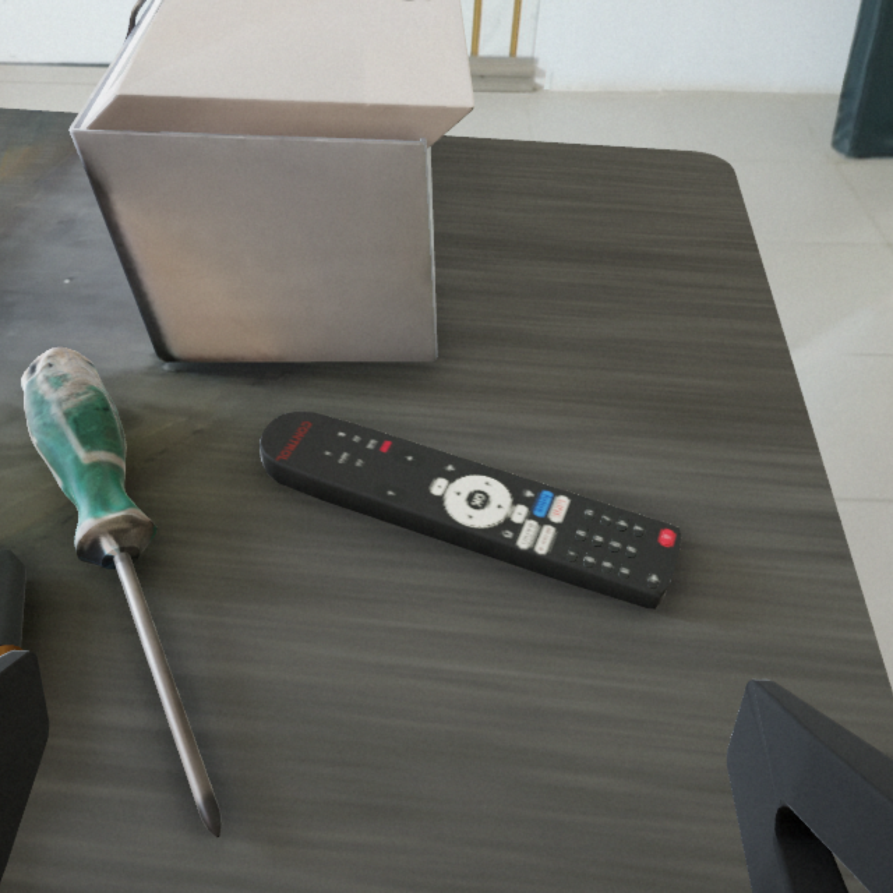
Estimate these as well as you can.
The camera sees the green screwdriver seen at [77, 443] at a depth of 35.0 cm.
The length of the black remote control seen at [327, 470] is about 17.6 cm.
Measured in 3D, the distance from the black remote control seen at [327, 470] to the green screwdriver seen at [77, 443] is 10.0 cm.
